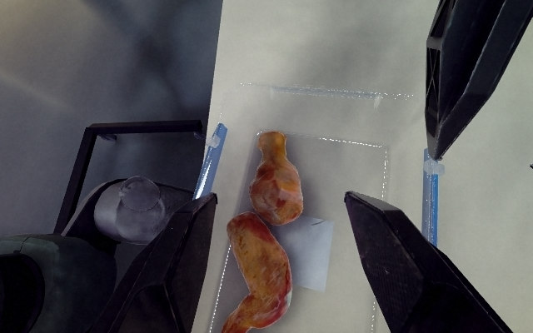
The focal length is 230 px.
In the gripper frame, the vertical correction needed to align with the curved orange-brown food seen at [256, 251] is 6.0 cm down.
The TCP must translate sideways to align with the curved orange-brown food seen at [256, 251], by 1.2 cm left.
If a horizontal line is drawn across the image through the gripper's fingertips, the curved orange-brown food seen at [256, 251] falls below it.
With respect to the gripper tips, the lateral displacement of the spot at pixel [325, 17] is 5.5 cm right.
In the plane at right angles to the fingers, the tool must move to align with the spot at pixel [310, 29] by 3.9 cm right and 7.8 cm up.
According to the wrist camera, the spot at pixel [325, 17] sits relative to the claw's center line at 8.8 cm up.
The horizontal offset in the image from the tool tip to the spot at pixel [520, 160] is 17.6 cm right.
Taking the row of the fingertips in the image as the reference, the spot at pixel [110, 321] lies below it.
